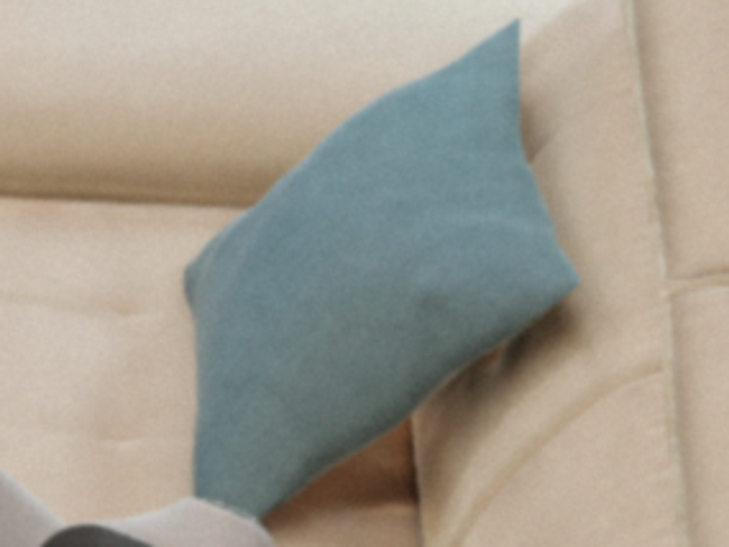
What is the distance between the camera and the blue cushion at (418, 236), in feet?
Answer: 14.4
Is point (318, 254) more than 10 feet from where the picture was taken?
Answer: yes
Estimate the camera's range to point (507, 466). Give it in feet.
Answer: 14.2
